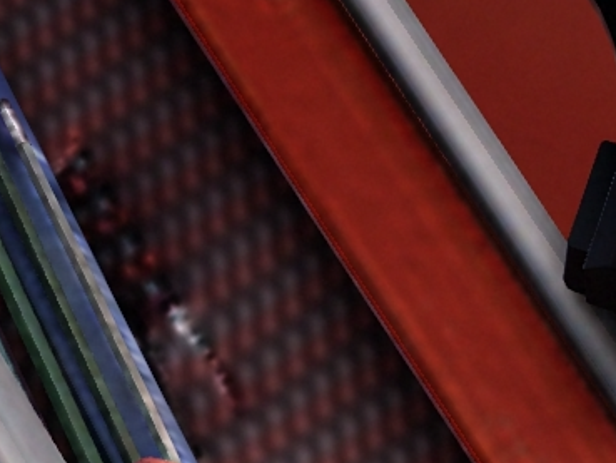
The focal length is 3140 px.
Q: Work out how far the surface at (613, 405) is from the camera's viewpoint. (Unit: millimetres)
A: 321 mm
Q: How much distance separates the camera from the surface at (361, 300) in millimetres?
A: 360 mm
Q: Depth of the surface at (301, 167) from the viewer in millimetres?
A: 333 mm
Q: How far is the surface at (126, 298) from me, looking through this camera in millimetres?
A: 365 mm
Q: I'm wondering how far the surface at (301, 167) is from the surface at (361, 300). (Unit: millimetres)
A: 32 mm
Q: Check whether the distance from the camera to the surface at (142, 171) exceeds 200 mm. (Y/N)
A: Y
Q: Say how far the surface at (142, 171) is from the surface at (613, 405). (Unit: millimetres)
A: 74 mm
